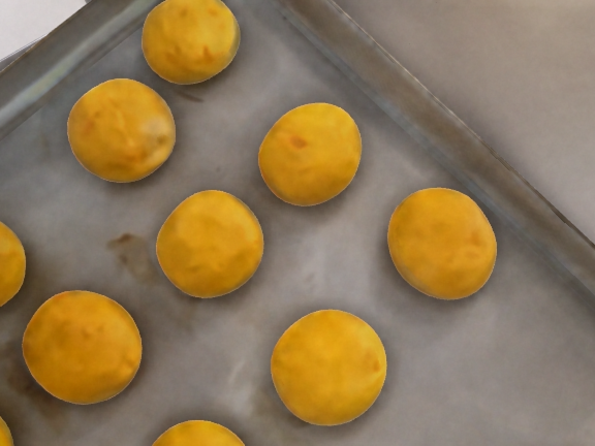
In this photo, of the spot at (45, 336) and the spot at (354, 107), the one closer to the camera is the spot at (45, 336).
From the lens, the spot at (107, 136) is about 48 centimetres away.
Seen from the camera, the spot at (572, 80) lies at a depth of 53 centimetres.
From the viewpoint of this photo, the spot at (303, 223) is 50 centimetres away.
The spot at (392, 242) lies at a distance from the spot at (572, 80) of about 19 centimetres.
The estimated depth of the spot at (392, 242) from the camera is 47 centimetres.
The estimated depth of the spot at (489, 78) from the camera is 53 centimetres.
